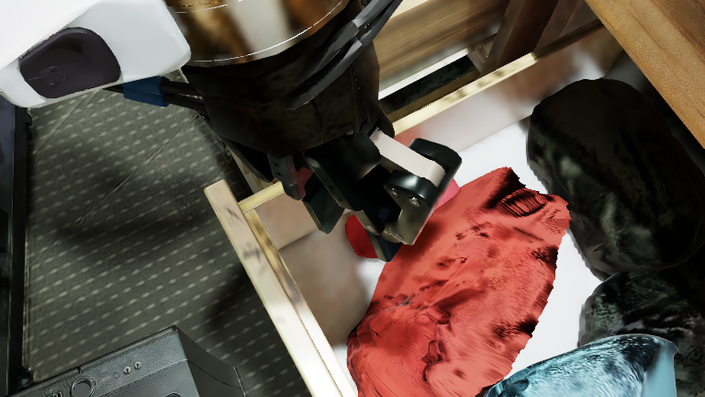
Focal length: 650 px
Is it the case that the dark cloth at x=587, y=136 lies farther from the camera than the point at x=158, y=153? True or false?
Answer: false
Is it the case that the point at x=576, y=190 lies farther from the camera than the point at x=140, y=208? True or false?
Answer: false
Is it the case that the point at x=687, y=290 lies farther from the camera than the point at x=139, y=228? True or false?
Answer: false
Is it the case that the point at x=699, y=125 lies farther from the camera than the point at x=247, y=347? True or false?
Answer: false
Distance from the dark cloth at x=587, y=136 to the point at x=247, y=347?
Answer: about 779 mm
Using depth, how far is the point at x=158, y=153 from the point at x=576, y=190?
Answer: about 935 mm
